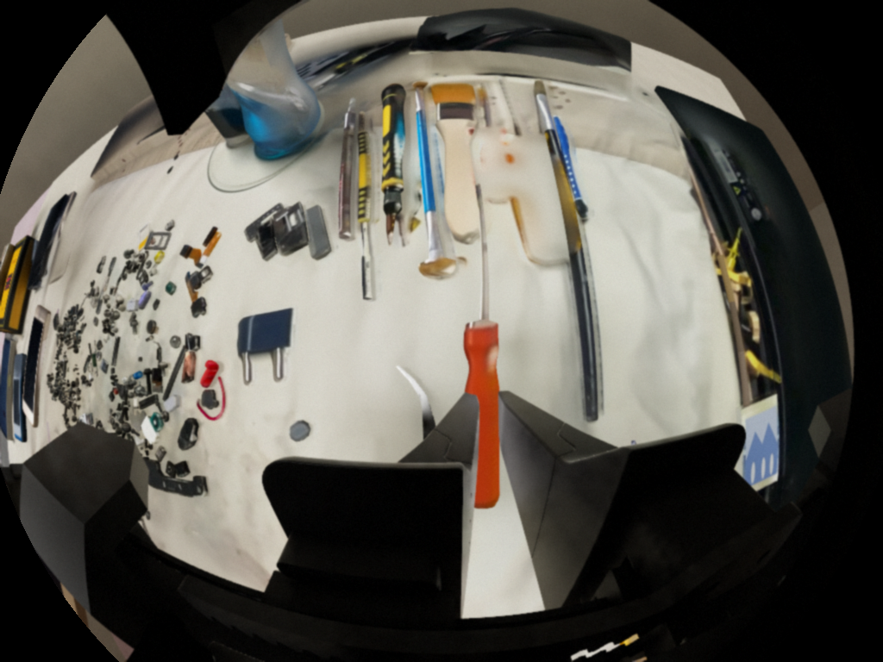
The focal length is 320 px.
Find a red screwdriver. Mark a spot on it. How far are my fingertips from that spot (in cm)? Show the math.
Where the fingertips would meet: at (483, 405), depth ≈ 11.0 cm
Red screwdriver: at (484, 358), depth ≈ 10.6 cm
Ahead = object depth - fingertip depth = 10.6 - 11.0 = -0.4 cm
Right of the fingertips ≈ 0.0 cm
Down from the fingertips ≈ -1.7 cm
Distance = sqrt(ahead^2 + right^2 + down^2) = sqrt((-0.4)^2 + 0.0^2 + (-1.7)^2) = 1.7 cm
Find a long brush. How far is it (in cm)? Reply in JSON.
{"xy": [571, 225], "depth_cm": 16.7}
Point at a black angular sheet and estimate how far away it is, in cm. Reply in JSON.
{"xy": [538, 39], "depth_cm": 17.6}
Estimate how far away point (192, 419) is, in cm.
14.9
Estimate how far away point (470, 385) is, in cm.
10.6
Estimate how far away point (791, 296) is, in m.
0.160
